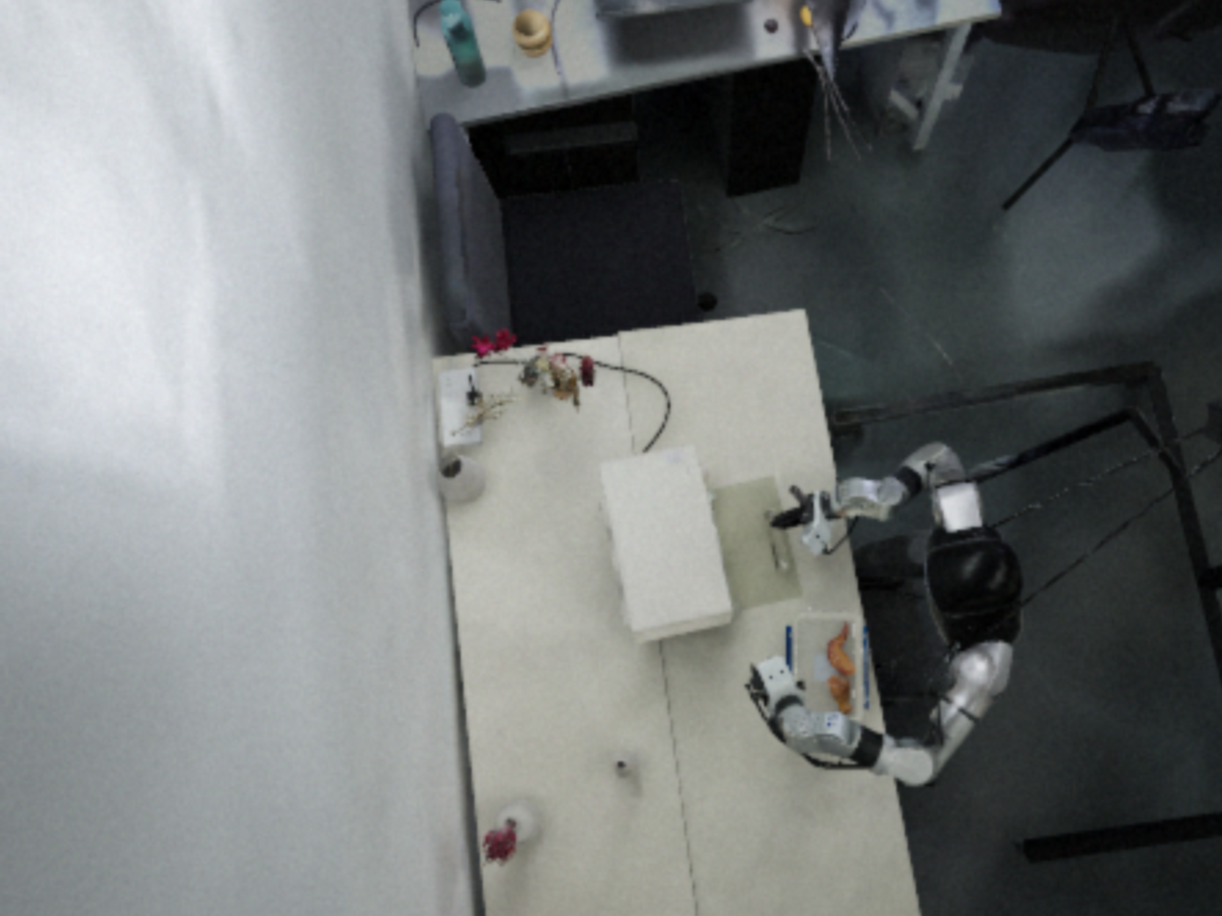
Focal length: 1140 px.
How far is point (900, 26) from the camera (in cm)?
254.1
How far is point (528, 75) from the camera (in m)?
2.501
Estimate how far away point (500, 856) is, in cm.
187.8
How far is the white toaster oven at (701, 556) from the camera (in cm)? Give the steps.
True span ≈ 32.5 cm
Opposite edges: (678, 447), (717, 625)
Apparent span = √((717 − 678)² + (625 − 447)²) = 182 px
Depth = focal length × true span / apparent span = 1140 × 32.5 / 182 = 203.6 cm
